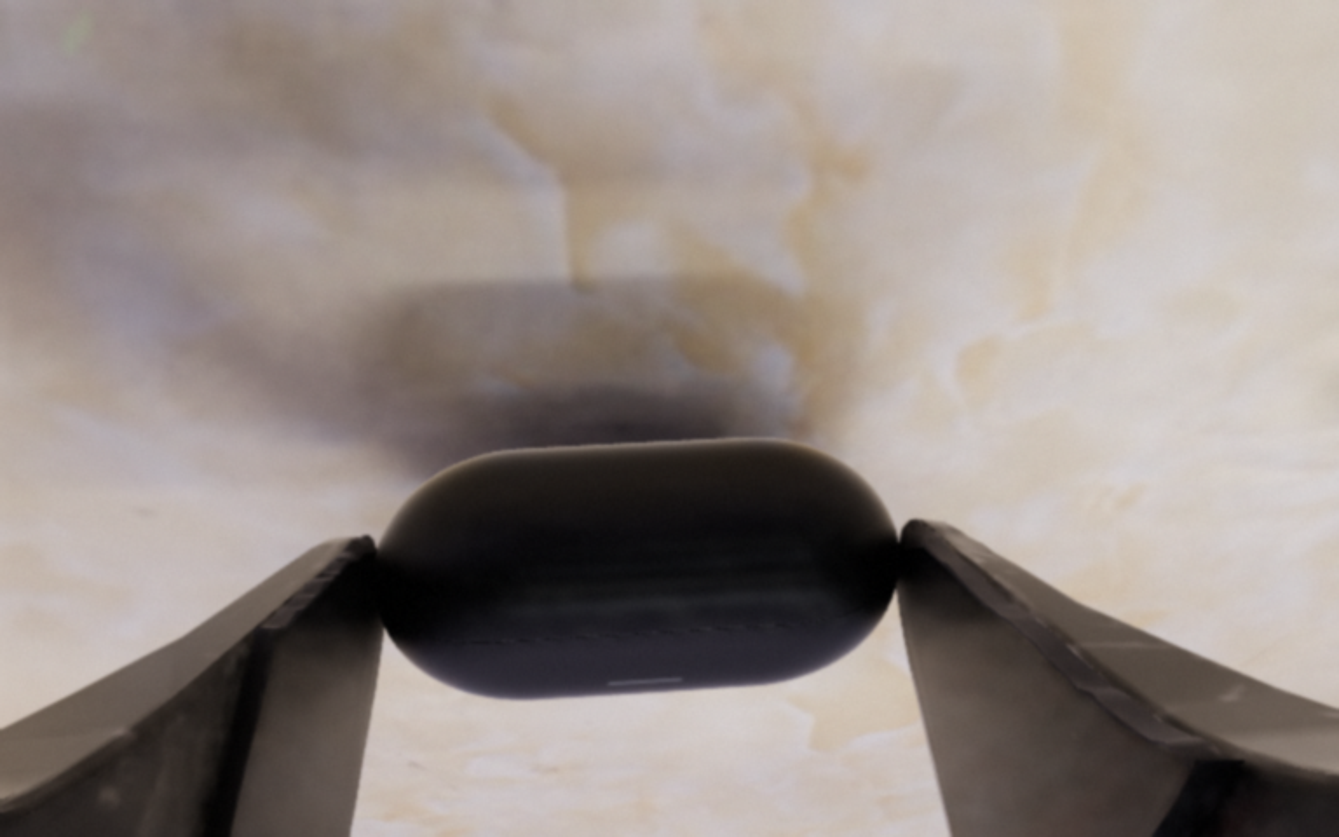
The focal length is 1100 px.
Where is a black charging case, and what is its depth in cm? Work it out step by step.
Position in the image: (658, 543)
Opposite edges: (373, 582), (899, 555)
Apparent size = √((899 − 373)² + (582 − 555)²) = 527 px
True size ≈ 6.5 cm
Distance = focal length × true size / apparent size = 1100 × 6.5 / 527 = 13.6 cm
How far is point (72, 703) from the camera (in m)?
0.09
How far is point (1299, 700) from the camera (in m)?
0.08
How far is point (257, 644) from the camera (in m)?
0.11
